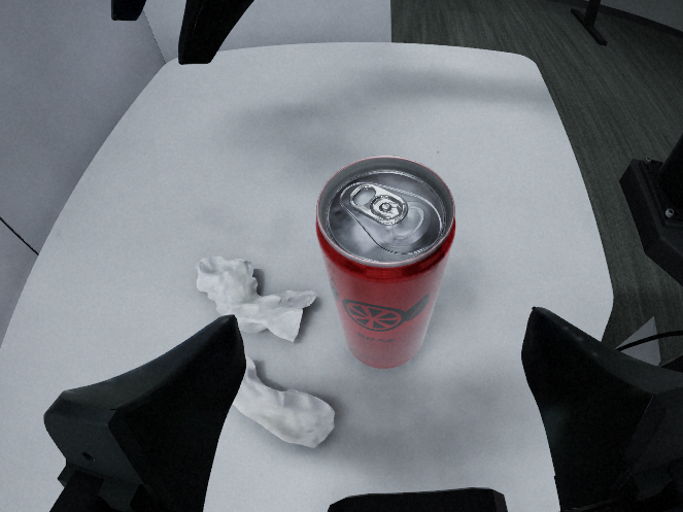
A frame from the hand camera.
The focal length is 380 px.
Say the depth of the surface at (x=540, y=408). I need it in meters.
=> 0.104
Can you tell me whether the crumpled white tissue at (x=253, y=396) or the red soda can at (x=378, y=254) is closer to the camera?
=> red soda can
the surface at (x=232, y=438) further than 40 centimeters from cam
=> nope
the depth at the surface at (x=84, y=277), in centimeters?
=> 31.9
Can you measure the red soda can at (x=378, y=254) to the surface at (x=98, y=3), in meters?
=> 0.541
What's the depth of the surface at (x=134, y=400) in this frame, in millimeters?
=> 66
